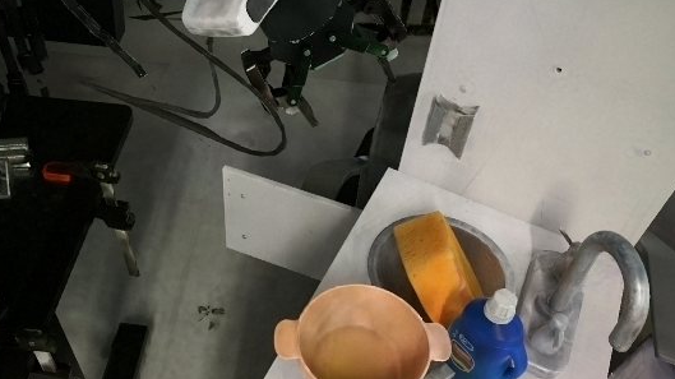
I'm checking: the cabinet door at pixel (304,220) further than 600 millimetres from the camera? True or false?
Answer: true
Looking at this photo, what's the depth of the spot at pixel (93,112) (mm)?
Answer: Around 1033 millimetres.
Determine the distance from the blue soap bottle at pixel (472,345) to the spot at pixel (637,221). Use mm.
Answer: I'd say 272 millimetres.
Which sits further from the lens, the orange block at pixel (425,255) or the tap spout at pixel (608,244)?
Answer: My answer is the orange block.
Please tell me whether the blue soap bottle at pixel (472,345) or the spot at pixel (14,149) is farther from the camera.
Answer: My answer is the spot at pixel (14,149).
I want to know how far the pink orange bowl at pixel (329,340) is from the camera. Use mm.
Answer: Around 628 millimetres.
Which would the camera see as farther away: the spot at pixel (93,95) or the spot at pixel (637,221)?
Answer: The spot at pixel (93,95) is the farther one.
